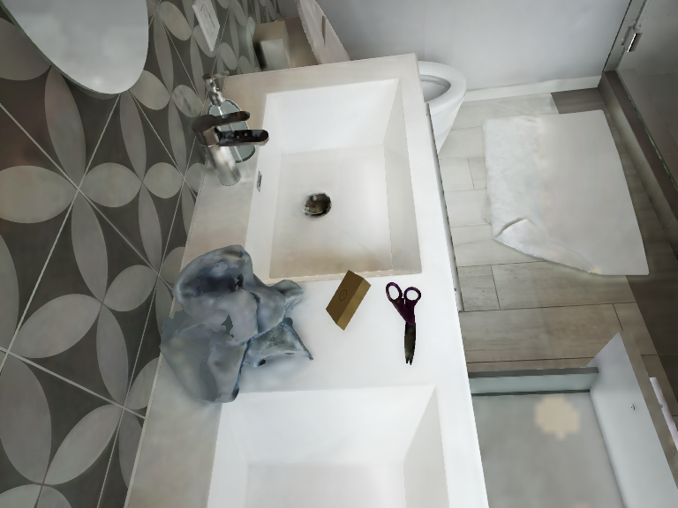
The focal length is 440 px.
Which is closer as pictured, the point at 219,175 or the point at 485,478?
the point at 485,478

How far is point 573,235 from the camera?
5.792 ft

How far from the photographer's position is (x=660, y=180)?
5.765ft

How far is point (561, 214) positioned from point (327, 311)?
1.47 m

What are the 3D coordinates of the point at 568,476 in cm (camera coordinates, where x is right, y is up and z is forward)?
(41.2, -40.1, 80.0)

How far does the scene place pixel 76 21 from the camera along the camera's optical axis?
0.58 m

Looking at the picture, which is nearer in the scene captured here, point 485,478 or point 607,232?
point 485,478

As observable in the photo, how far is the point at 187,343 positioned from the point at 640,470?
2.471 ft

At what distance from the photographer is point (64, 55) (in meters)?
0.55

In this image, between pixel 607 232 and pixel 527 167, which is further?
pixel 527 167

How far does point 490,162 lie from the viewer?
6.678 ft

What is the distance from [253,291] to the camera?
2.316 feet

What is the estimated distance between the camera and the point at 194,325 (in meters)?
0.70

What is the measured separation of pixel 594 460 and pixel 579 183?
1.41 meters

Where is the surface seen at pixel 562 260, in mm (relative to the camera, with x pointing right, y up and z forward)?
(859, -25, 1705)

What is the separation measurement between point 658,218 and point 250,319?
5.894ft

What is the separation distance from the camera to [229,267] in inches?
28.91
